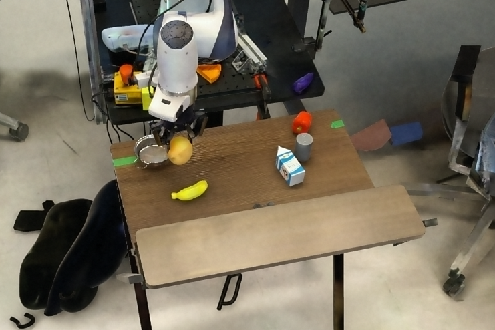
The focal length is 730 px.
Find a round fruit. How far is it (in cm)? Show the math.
Pixel: (177, 155)
Edge pixels: (177, 164), (183, 137)
Size in the image = sqrt((183 - 177)^2 + (164 - 137)^2) = 28 px
Physical size: about 6.8 cm
Depth = focal length * physical size / size in the image = 730 * 6.8 / 28 = 177.3 cm
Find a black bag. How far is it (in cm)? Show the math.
Pixel: (107, 241)
Edge pixels: (73, 243), (118, 267)
Size in the image = sqrt((118 - 73)^2 + (267 - 243)^2) = 51 px
Physical size: about 16.5 cm
Depth = focal length * physical size / size in the image = 730 * 16.5 / 51 = 236.2 cm
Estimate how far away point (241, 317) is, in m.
2.438
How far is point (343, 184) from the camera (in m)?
1.851
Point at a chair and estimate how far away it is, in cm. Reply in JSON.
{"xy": [475, 103], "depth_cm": 229.2}
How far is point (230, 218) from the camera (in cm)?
161.3
